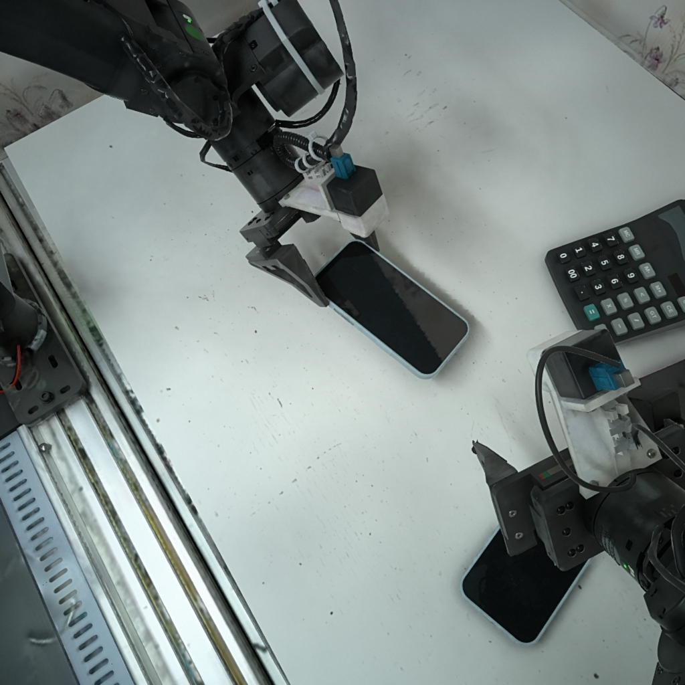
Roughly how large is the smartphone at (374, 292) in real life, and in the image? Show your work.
Physical span ≈ 14.5 cm
Edge pixels: (332, 258), (450, 353)
Apparent span = sqrt((450 - 332)^2 + (353 - 258)^2) = 151 px
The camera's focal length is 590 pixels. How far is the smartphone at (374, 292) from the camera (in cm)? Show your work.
Distance = focal length * physical span / apparent span = 590 * 14.5 / 151 = 56.7 cm
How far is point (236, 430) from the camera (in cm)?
57.2
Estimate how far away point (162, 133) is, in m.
0.728
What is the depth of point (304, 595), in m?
0.510
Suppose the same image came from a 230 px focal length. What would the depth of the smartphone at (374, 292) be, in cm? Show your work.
Distance = focal length * physical span / apparent span = 230 * 14.5 / 151 = 22.1 cm
